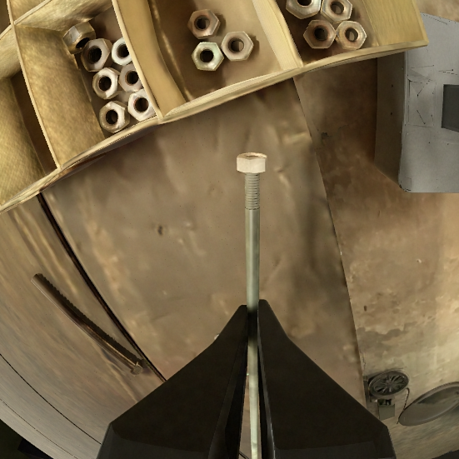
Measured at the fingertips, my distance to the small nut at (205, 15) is 12 cm.
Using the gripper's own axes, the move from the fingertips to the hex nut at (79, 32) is 7 cm to the left, 11 cm up and 2 cm forward.
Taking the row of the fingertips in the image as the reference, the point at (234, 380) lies below it.
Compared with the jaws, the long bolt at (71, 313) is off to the left.
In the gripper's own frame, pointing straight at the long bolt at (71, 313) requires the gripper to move down.
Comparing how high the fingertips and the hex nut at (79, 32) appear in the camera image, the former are lower.
